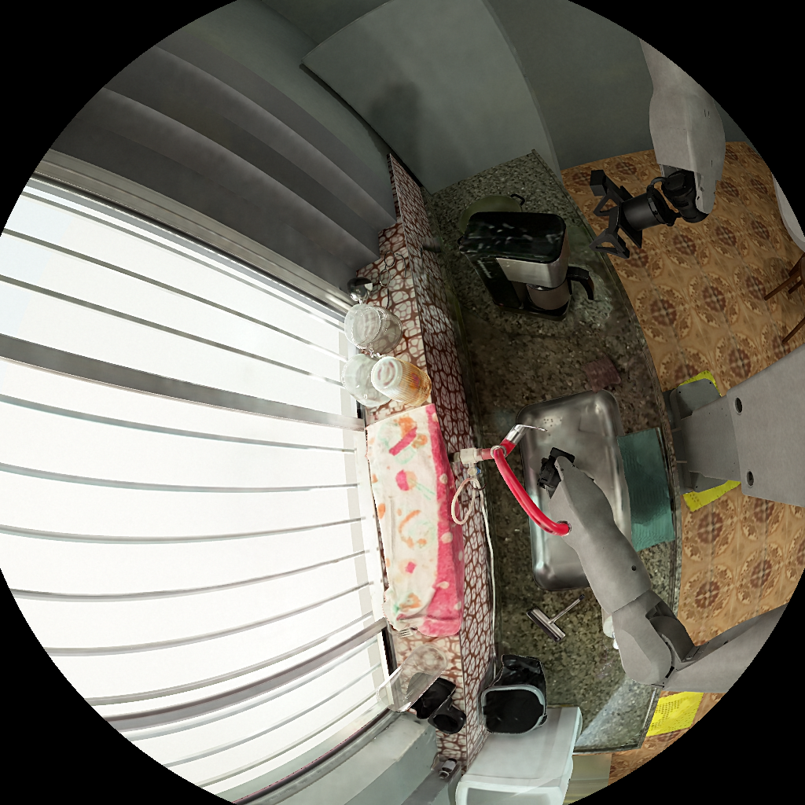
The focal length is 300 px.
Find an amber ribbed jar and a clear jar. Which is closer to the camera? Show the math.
Amber ribbed jar: at (402, 384), depth ≈ 56.4 cm
Clear jar: at (363, 319), depth ≈ 63.8 cm
Compare the depths: 56.4 < 63.8
Closer to the camera: amber ribbed jar
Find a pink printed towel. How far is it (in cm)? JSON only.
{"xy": [417, 450], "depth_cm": 64.3}
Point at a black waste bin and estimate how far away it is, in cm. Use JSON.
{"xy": [520, 689], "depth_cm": 46.7}
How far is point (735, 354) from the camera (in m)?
0.932
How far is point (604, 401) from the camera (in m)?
0.763
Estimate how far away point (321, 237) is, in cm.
69.1
